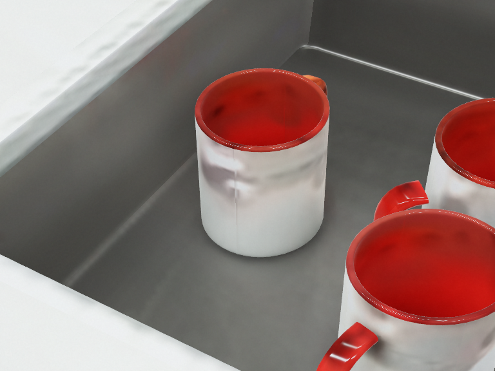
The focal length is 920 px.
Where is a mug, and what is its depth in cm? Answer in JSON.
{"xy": [288, 124], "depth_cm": 63.1}
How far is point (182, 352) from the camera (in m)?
0.365
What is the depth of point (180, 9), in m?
0.573
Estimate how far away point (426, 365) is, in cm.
46.7
